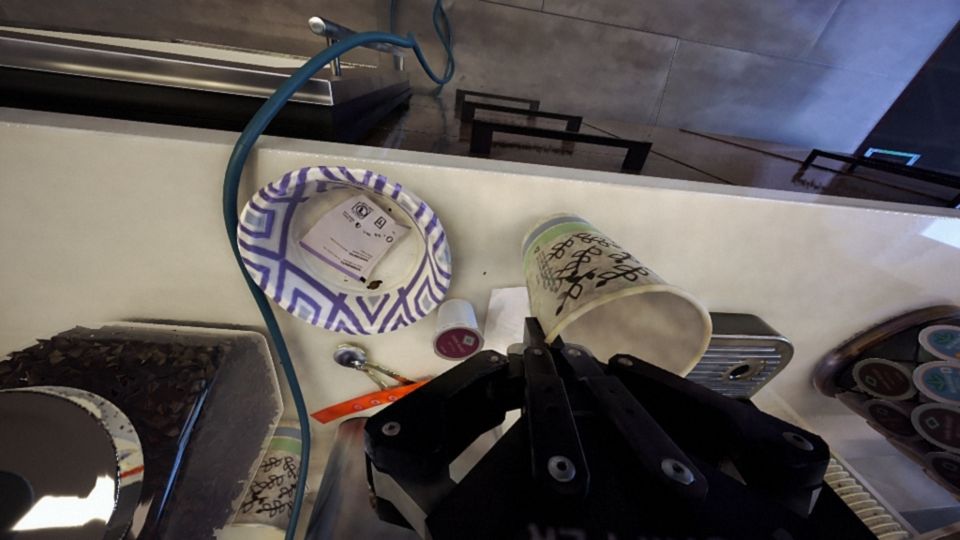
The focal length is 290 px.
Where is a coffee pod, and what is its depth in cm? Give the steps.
Pixel: (452, 337)
Edge pixels: (452, 360), (467, 302)
Apparent size = √((467 - 452)² + (360 - 302)²) = 60 px
Real size ≈ 5.9 cm
Distance = focal length · real size / apparent size = 290 · 5.9 / 60 = 28.5 cm
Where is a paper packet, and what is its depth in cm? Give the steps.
Pixel: (350, 251)
Edge pixels: (328, 212), (380, 257)
Apparent size = √((380 - 328)² + (257 - 212)²) = 69 px
Real size ≈ 5.4 cm
Distance = focal length · real size / apparent size = 290 · 5.4 / 69 = 22.7 cm
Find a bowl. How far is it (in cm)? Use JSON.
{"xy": [411, 277], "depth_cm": 27.3}
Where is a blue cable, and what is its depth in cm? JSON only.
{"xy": [289, 89], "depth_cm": 21.0}
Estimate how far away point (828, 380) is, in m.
0.439
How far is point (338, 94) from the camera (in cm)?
25.4
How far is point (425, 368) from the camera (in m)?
0.359
